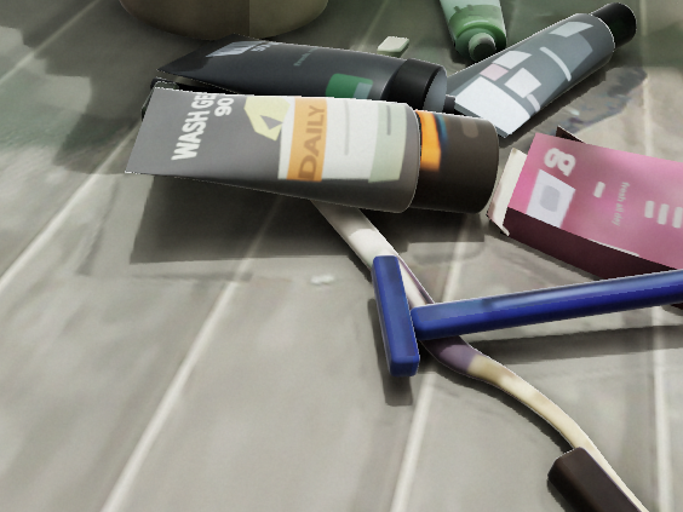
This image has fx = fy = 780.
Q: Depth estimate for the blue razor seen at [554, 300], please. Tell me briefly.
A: 8.6 in from the camera.
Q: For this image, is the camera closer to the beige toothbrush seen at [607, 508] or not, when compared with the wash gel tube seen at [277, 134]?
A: yes
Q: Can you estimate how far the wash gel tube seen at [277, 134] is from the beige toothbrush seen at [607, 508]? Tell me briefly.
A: Roughly 5.5 in.
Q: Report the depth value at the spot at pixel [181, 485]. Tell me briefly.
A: 7.5 in from the camera.
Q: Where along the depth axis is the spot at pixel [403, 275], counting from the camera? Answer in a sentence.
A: I'd say 9.3 in.
